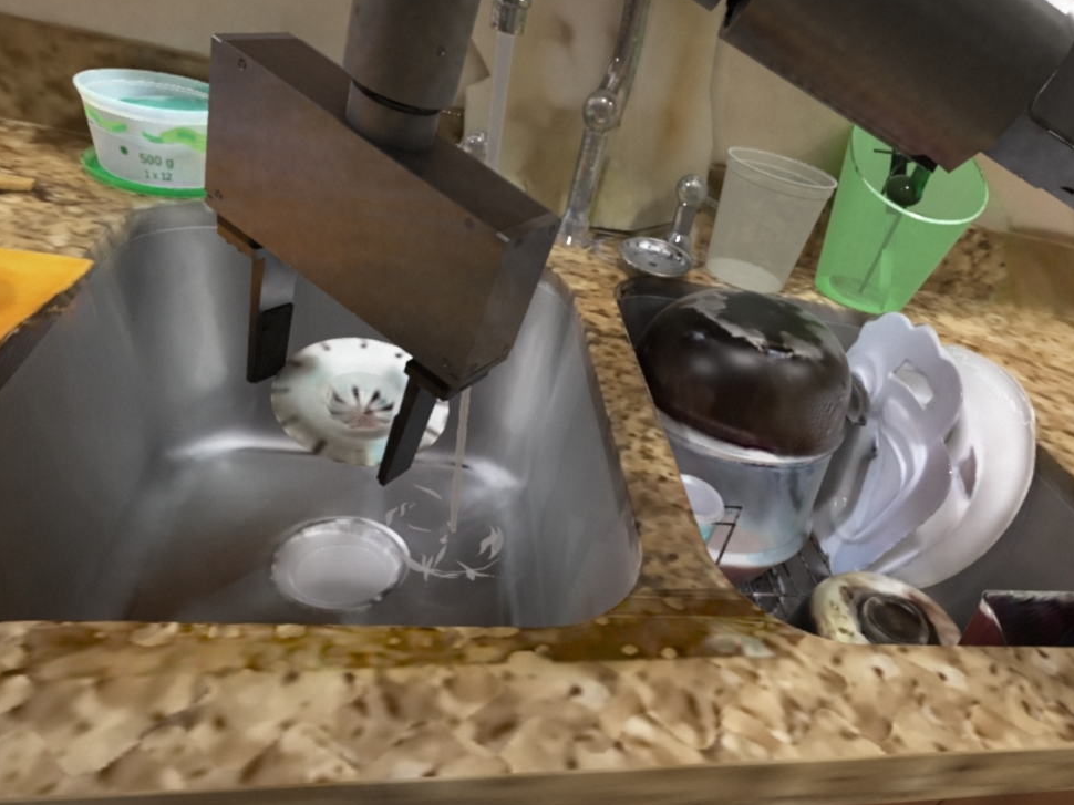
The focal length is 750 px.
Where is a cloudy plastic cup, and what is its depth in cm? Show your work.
Location: (786, 196)
Opposite edges: (718, 207), (808, 237)
Size in the image = √((808 − 718)² + (237 − 207)²) = 95 px
Physical size ≈ 9.3 cm
Depth = focal length × physical size / size in the image = 750 × 9.3 / 95 = 73.4 cm
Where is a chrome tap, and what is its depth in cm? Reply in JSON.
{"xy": [609, 109], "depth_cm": 67.1}
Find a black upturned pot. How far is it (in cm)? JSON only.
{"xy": [749, 382], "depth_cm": 60.0}
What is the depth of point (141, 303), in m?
0.611
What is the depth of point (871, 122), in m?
0.257
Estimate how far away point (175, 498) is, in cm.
67.1
